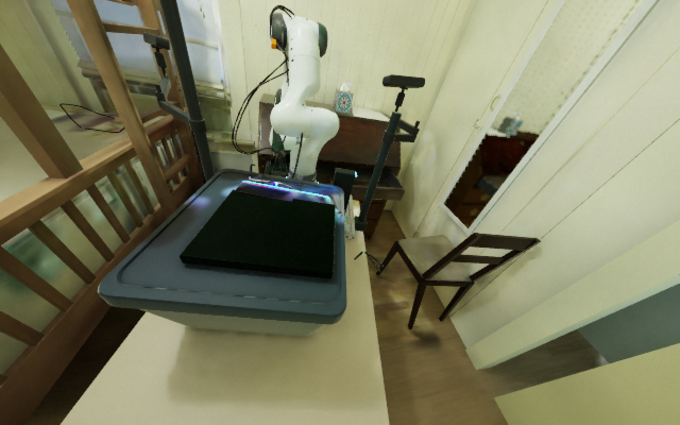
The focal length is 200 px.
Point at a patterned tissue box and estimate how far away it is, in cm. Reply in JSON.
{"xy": [339, 105], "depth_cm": 141.9}
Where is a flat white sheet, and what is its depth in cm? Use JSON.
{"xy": [373, 114], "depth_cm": 159.2}
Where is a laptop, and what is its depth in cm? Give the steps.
Pixel: (255, 238)
Edges: (208, 220), (334, 234)
Size in the image = √((334 − 208)² + (234 − 220)²) = 127 px
Real size ≈ 27.3 cm
Depth = focal length × real size ÷ size in the image = 200 × 27.3 ÷ 127 = 43.0 cm
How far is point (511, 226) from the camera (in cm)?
109.8
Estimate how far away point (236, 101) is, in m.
1.469
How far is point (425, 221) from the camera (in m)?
1.823
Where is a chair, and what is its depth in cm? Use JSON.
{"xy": [426, 264], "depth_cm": 125.8}
